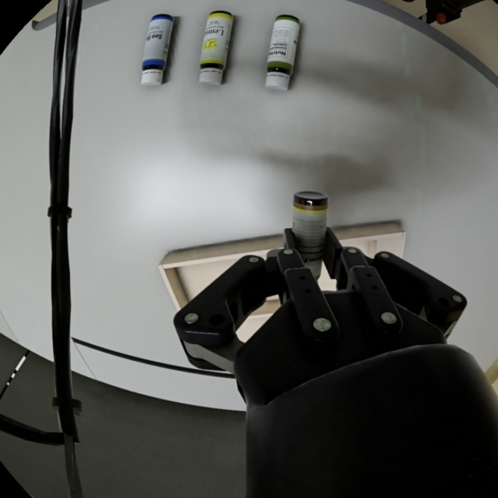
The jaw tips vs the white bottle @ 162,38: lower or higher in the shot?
lower
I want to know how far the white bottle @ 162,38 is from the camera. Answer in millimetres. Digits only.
131
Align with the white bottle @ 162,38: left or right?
left
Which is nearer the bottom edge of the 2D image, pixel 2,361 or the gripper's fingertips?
pixel 2,361
